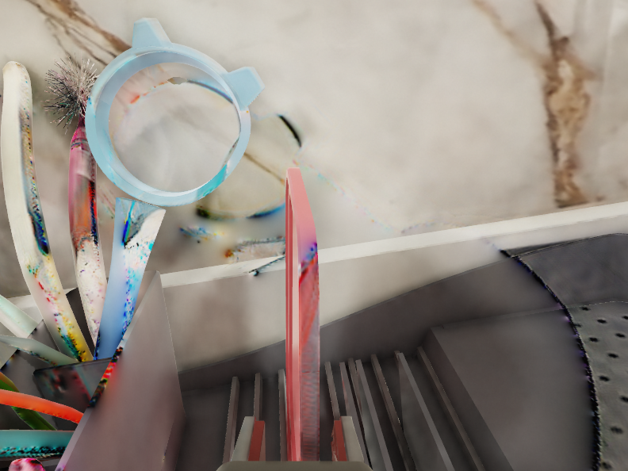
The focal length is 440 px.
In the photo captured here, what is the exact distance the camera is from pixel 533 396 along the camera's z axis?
279mm

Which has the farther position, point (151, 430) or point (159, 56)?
point (159, 56)

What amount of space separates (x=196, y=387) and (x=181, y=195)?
0.563 feet

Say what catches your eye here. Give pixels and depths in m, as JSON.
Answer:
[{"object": "pink utensil", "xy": [24, 469], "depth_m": 0.178}, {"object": "light blue strainer", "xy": [153, 151], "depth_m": 0.306}, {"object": "thin red slab", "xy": [306, 403], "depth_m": 0.143}]

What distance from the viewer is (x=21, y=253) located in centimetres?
25.4

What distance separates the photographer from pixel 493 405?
27.5 cm

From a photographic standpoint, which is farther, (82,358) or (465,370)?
(465,370)

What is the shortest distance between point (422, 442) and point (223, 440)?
145 mm

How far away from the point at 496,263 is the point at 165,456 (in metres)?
0.27

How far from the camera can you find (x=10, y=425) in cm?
22.4

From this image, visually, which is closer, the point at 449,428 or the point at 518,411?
the point at 518,411

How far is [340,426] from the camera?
0.448 feet

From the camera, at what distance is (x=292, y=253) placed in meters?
0.27

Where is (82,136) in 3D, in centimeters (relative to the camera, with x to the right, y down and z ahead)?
(-15.4, -6.6, 28.5)

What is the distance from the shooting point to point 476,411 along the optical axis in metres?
0.27

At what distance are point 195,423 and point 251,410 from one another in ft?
0.14

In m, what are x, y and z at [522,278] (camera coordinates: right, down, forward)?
(0.164, 0.034, 0.350)

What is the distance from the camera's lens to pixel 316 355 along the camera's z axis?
5.41 inches
